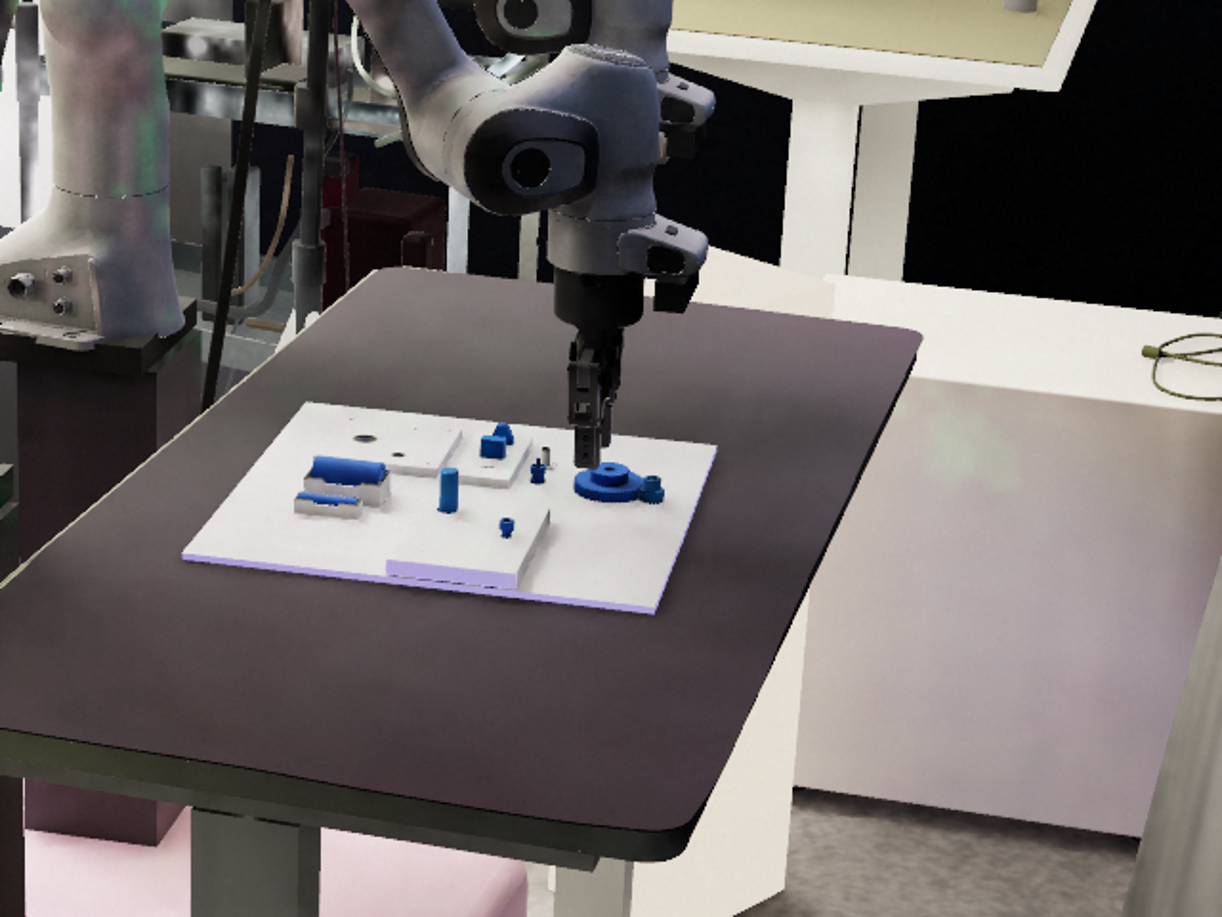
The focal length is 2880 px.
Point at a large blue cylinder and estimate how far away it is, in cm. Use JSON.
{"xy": [335, 474], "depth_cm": 242.1}
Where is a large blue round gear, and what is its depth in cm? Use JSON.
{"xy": [600, 491], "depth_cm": 245.7}
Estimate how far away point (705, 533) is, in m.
2.423
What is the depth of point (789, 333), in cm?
296.0
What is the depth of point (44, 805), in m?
2.925
